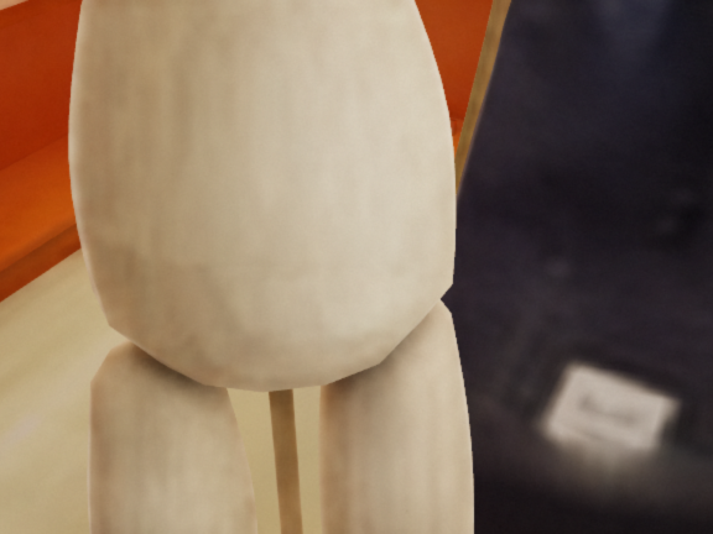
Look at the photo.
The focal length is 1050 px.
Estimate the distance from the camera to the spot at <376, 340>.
Its depth is about 4.0 inches.
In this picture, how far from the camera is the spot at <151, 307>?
3.9 inches or so.
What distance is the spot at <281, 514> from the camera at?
Somewhere near 5.5 inches.
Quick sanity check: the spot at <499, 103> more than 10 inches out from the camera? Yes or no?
Yes.
